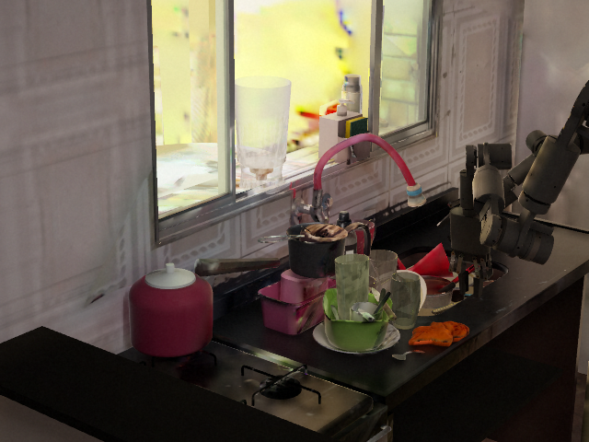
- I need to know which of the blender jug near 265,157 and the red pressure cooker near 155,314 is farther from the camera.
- The blender jug
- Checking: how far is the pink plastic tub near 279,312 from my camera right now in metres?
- 2.62 m
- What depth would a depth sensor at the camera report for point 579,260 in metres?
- 3.12 m
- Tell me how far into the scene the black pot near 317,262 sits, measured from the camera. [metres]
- 2.62 m
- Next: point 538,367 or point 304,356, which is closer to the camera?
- Point 304,356
